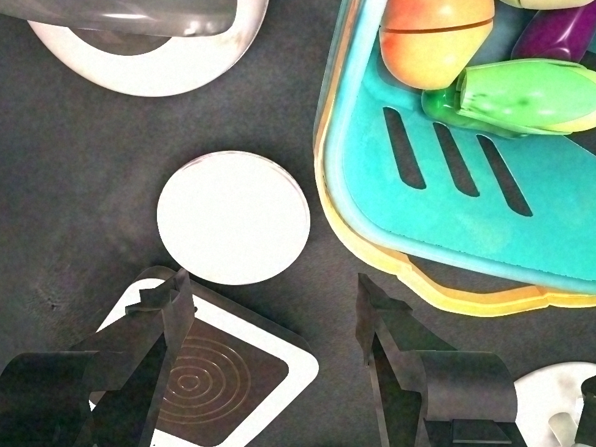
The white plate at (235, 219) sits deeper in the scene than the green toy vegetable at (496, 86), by 8.7 centimetres.
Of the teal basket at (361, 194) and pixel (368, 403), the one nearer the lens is the teal basket at (361, 194).
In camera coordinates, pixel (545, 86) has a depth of 24.9 centimetres.
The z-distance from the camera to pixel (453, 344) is 42.2 centimetres.
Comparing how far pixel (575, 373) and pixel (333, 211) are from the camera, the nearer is pixel (333, 211).
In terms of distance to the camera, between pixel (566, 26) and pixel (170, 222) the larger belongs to pixel (170, 222).
